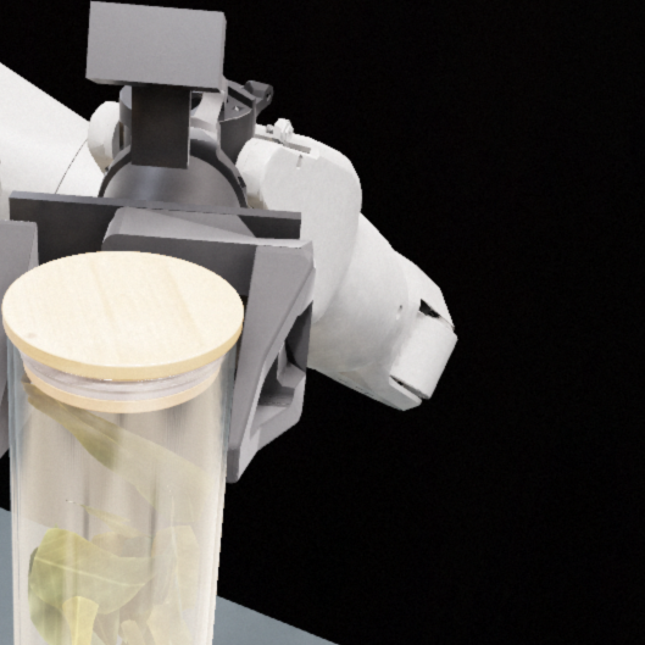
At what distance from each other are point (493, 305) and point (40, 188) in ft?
2.528

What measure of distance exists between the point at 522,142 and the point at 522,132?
0.012 metres

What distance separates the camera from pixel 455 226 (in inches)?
58.16

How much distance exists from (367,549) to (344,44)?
781 mm

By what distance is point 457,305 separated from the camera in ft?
4.996

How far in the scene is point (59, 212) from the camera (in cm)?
38.9

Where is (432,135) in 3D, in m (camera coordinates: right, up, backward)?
(0.142, 0.241, -1.440)

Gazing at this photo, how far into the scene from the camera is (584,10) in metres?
1.297

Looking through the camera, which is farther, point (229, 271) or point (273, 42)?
point (273, 42)

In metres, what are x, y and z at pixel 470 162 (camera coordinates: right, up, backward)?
(0.189, 0.205, -1.433)

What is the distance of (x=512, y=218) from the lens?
4.721 feet

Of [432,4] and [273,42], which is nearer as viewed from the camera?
[432,4]

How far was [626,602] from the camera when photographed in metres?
1.596

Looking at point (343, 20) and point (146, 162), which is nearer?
point (146, 162)

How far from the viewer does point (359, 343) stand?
72.3cm

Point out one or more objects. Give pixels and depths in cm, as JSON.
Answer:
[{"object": "tall clear glass jar", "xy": [106, 529], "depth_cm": 31.8}]

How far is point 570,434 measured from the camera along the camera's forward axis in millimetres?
1528

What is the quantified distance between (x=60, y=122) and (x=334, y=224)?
39.3cm
